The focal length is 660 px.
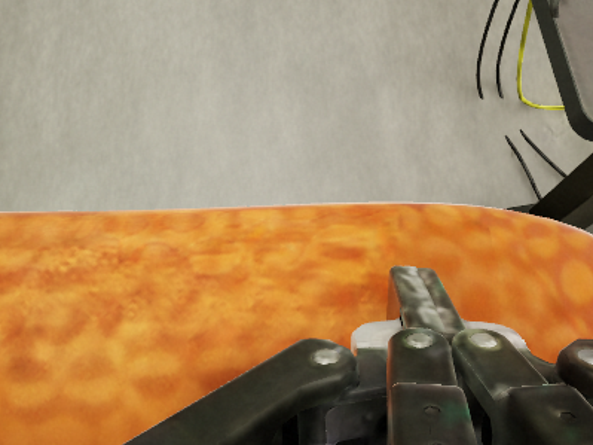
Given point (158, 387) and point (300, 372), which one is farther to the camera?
point (158, 387)

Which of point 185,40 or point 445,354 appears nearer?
point 445,354

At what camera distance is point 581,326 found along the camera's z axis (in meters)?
0.182

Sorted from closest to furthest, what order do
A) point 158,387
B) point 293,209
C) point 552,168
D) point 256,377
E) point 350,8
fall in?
1. point 256,377
2. point 158,387
3. point 293,209
4. point 552,168
5. point 350,8

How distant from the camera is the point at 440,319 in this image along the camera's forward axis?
0.140m

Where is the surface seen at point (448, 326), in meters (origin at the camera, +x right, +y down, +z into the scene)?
(0.031, 0.022, 0.136)

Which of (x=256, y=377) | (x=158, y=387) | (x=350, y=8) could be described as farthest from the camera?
(x=350, y=8)

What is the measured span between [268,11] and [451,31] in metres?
0.364

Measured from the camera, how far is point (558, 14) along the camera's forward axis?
43.5 centimetres

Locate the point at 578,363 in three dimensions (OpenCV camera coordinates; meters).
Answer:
(0.051, 0.025, 0.118)

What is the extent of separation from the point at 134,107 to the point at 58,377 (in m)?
1.130

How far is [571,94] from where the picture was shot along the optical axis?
0.427 m

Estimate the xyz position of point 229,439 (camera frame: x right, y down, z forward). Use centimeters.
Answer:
(-1.0, 3.2, 9.8)

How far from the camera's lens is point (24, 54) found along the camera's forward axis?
1272mm

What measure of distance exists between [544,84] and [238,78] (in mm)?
590

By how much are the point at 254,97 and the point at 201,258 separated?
1103 mm

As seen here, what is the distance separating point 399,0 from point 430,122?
0.273 m

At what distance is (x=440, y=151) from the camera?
1225mm

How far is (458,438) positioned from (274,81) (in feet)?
3.976

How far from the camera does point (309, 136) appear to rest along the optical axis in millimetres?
1230

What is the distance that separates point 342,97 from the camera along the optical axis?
125.5cm

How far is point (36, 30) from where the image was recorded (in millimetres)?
1288

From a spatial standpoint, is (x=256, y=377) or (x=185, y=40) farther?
(x=185, y=40)
